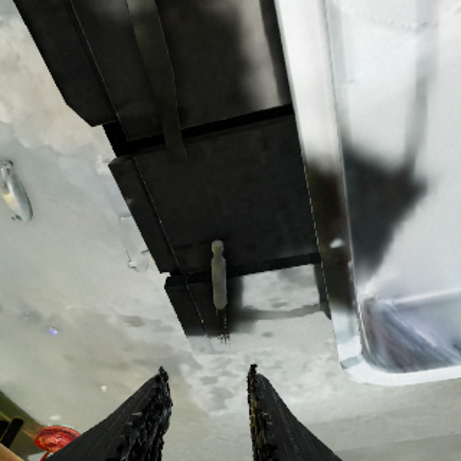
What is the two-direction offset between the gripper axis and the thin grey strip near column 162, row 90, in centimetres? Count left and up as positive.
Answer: +2.2, +10.7
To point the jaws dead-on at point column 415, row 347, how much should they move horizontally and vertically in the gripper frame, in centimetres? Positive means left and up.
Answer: -11.3, -2.8
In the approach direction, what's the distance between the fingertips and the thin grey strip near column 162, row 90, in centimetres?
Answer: 4.8
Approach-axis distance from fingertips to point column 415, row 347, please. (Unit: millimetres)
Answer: 59
